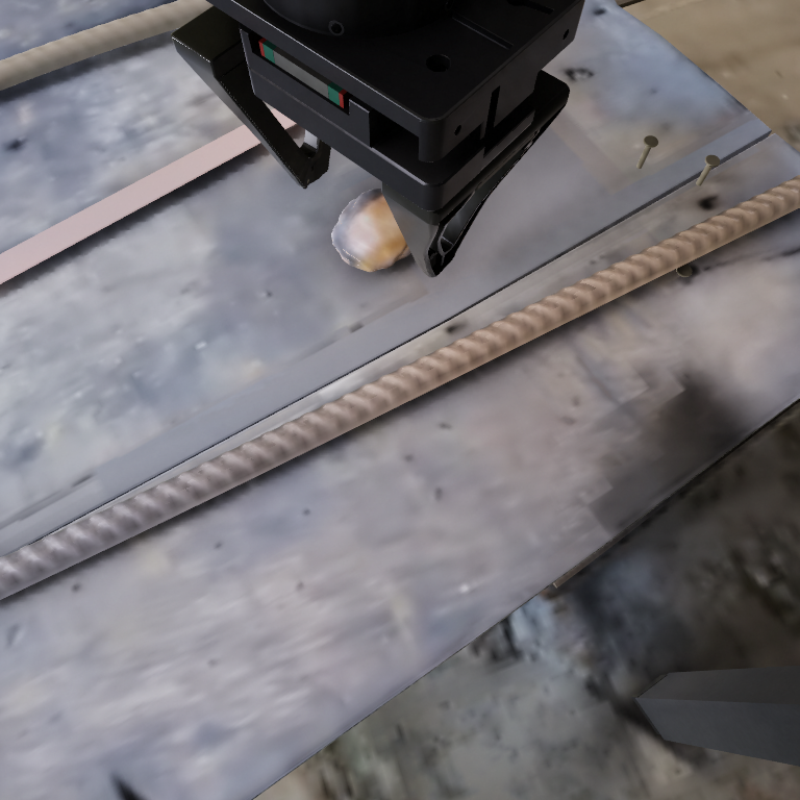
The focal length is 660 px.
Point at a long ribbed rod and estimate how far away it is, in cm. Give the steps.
Location: (239, 465)
Opposite edges: (392, 371), (406, 402)
Size in the image = sqrt((406 - 392)**2 + (402 - 371)**2) = 34 px
True size ~ 1.2 cm
Distance = focal length * true size / size in the image = 660 * 1.2 / 34 = 23.3 cm
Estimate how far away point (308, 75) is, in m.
0.165
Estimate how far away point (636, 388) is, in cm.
25.3
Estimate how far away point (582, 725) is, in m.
0.669
